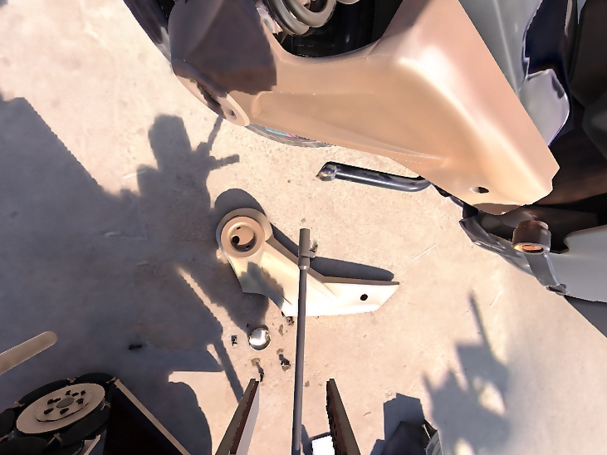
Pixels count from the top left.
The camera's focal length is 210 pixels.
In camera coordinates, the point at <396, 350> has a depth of 20 inches.
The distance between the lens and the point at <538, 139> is 6 inches.
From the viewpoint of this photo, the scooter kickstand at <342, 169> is 11 inches away.
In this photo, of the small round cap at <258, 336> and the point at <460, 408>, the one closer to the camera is the small round cap at <258, 336>.
